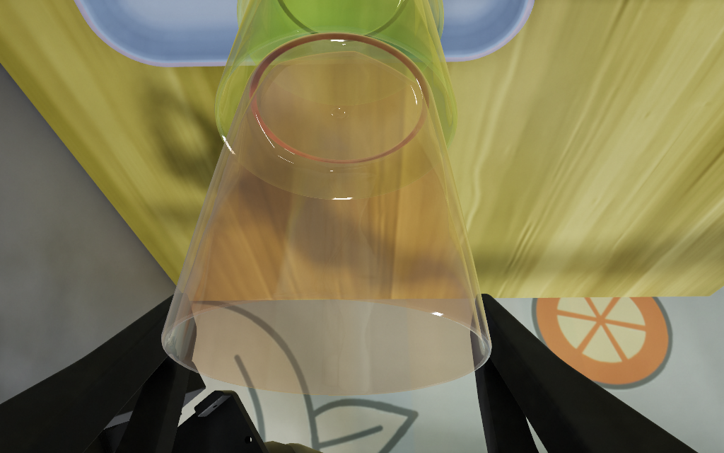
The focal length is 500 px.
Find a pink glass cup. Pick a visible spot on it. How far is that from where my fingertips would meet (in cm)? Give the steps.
Where the fingertips would meet: at (332, 310), depth ≈ 12.6 cm
Pink glass cup: at (348, 183), depth ≈ 9.5 cm
Forward = object depth - fingertip depth = 9.5 - 12.6 = -3.1 cm
Right of the fingertips ≈ 0.5 cm
Down from the fingertips ≈ -3.0 cm
Straight-line distance = √(forward² + right² + down²) = √((-3.1)² + 0.5² + (-3.0)²) = 4.3 cm
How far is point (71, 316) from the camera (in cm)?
34.9
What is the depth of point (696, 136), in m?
0.342
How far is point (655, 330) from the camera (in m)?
0.562
